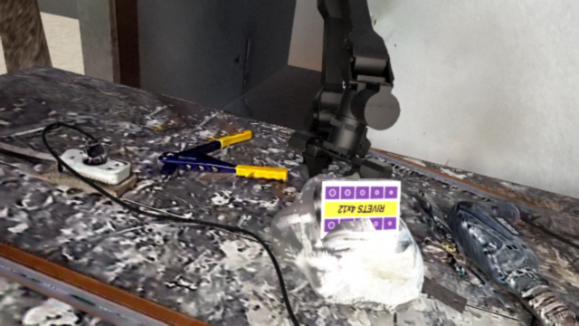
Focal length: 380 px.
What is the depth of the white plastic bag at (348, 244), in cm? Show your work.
True size: about 20.1 cm
Edges: (297, 195), (412, 306)
Size in the image = sqrt((412 - 297)^2 + (306 - 195)^2) = 160 px
Distance from the camera = focal length * true size / size in the image = 380 * 20.1 / 160 = 47.7 cm
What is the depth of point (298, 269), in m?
0.532
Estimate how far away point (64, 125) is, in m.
0.647
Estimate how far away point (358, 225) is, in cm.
49.7
